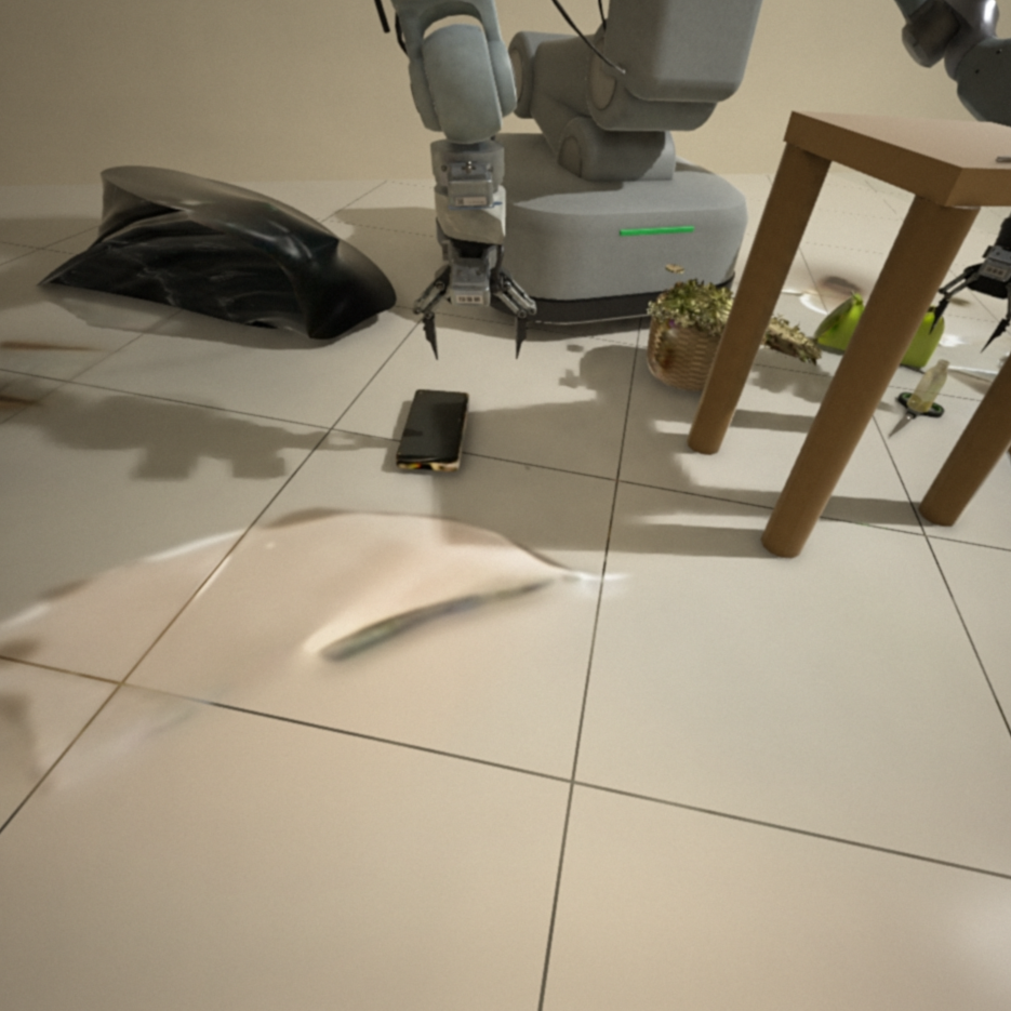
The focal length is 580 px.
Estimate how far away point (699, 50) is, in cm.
86.4
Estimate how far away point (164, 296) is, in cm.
110.2
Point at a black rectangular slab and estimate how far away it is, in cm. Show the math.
Pixel: (424, 443)
Edges: (405, 425), (463, 435)
Apparent size = √((463 − 405)² + (435 − 425)²) = 59 px
Physical size ≈ 8.8 cm
Depth = focal length × physical size ÷ apparent size = 580 × 8.8 ÷ 59 = 86.5 cm
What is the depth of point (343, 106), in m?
1.72
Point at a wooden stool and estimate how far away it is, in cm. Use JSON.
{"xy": [946, 203], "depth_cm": 48.3}
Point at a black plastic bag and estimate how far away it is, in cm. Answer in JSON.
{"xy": [191, 241], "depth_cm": 96.8}
